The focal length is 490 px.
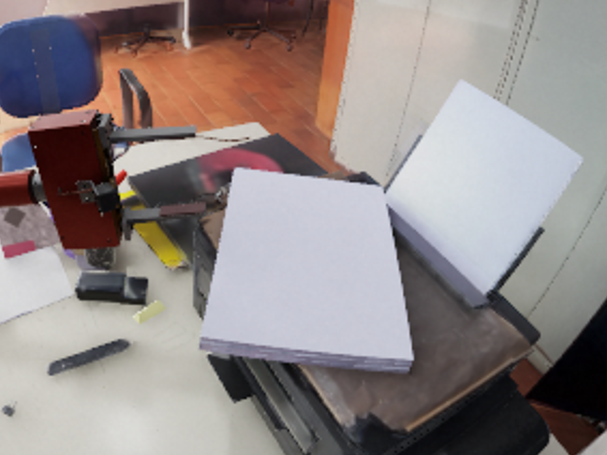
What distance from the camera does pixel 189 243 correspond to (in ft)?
2.541

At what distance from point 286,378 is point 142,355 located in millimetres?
244

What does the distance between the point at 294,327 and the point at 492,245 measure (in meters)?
0.295

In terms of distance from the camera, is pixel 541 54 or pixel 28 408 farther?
pixel 541 54

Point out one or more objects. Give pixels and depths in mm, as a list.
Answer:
- white paper (515, 181): 602 mm
- small rectangular block (110, 290): 667 mm

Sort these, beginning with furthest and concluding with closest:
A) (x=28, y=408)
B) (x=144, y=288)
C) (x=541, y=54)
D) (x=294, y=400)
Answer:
(x=541, y=54), (x=144, y=288), (x=28, y=408), (x=294, y=400)

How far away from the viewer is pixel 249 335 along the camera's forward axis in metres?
0.470

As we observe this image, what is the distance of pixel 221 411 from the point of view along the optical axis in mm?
589

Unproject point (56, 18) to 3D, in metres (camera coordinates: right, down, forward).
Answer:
(-0.825, -0.721, 1.408)

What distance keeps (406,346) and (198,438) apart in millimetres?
274

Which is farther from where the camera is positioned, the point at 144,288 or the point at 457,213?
the point at 144,288

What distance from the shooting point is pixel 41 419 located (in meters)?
0.517

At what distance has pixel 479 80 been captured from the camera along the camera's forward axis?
5.205ft

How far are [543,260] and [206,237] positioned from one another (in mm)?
1341

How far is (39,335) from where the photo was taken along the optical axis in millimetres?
609

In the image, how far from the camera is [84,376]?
581 mm

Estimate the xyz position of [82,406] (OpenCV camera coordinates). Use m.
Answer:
(-0.271, 0.234, 0.547)

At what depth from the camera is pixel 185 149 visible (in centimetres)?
103.0
